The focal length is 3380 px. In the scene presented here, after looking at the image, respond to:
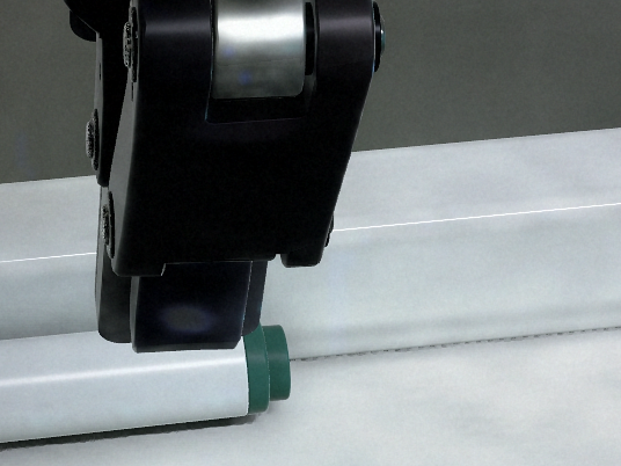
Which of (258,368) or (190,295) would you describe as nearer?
(190,295)

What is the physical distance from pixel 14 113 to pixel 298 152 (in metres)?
0.551

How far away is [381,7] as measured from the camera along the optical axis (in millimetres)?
917

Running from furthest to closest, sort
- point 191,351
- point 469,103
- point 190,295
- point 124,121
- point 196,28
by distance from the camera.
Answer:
point 469,103 → point 191,351 → point 190,295 → point 124,121 → point 196,28

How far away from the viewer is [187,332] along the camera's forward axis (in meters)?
0.439

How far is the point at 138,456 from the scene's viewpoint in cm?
57.3

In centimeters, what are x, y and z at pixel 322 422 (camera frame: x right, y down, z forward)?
(0.2, 3.3, 58.1)

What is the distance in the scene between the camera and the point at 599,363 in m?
0.595

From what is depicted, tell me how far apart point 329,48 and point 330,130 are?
16mm

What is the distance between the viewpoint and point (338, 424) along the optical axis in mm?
580

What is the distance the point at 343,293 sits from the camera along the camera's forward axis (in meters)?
0.587

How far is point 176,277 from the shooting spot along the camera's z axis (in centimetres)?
42.9

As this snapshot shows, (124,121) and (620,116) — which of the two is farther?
(620,116)

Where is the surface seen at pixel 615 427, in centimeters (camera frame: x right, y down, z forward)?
(5.2, 3.3, 58.1)

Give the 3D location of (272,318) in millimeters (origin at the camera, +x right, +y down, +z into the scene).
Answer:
(-7, 15, 588)

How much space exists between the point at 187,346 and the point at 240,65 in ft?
0.312

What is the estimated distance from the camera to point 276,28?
1.160 feet

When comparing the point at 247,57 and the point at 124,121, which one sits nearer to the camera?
the point at 247,57

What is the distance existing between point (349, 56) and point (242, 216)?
38 mm

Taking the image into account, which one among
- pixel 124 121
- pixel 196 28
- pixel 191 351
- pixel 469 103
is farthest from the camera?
pixel 469 103

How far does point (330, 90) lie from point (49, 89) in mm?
561

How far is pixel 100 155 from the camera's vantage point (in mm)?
411

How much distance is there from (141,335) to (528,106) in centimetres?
51.8
